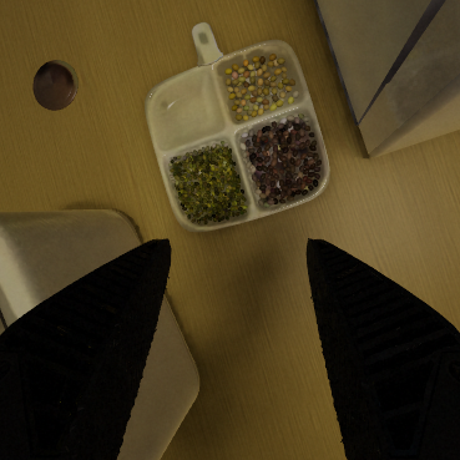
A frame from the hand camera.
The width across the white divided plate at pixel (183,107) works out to 16.7 centimeters.
